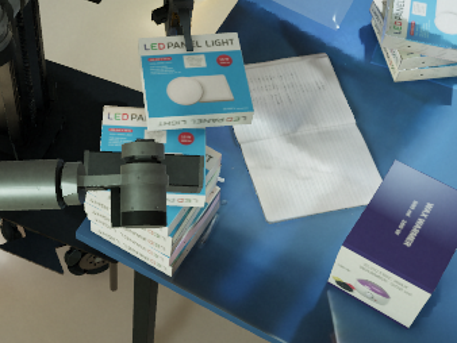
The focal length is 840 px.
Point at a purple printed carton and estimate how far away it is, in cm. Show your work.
Position in the image: (404, 222)
Edges: (367, 306), (435, 179)
Apparent span = sqrt((435 - 367)**2 + (306 - 179)**2) = 144 px
Physical span ~ 25.0 cm
Depth = focal length * physical span / apparent span = 840 * 25.0 / 144 = 145.8 cm
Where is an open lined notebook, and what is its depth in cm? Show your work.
Position in the image: (300, 122)
Edges: (243, 157), (354, 117)
Apparent span = sqrt((354 - 243)**2 + (157 - 117)**2) = 118 px
Physical span ~ 25.0 cm
Depth = focal length * physical span / apparent span = 840 * 25.0 / 118 = 178.0 cm
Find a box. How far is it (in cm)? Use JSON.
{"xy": [107, 234], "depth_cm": 155.3}
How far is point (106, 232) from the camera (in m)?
1.55
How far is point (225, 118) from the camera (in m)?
1.41
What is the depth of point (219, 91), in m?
1.42
